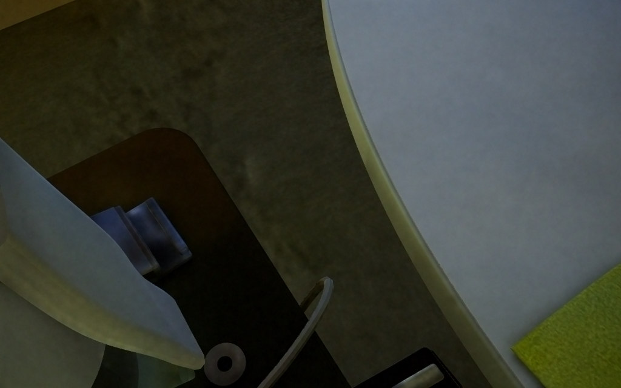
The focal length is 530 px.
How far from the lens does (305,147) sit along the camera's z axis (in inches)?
47.92

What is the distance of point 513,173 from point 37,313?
283 millimetres

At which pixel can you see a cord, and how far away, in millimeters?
(327, 292), 245 millimeters

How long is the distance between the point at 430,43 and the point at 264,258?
0.201 m

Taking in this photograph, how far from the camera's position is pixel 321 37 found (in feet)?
4.591

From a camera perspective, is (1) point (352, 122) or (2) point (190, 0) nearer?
(1) point (352, 122)

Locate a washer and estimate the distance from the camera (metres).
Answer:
(236,354), 0.243 metres

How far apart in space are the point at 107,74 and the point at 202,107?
0.924 ft

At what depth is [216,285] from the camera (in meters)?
0.263

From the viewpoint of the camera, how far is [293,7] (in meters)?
1.464

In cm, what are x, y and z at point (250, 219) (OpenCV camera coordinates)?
(-12.8, 5.3, 112.6)

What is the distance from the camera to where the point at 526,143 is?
1.059 ft

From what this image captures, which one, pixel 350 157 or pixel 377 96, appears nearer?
pixel 377 96

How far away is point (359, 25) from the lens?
14.99 inches

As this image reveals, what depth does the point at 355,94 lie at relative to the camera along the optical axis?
1.140ft

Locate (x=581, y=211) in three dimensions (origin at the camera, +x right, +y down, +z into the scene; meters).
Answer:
(0.152, 0.010, 0.298)

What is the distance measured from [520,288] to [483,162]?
80 mm

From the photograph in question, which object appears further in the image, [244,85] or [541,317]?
[244,85]

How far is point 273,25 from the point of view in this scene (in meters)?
1.431
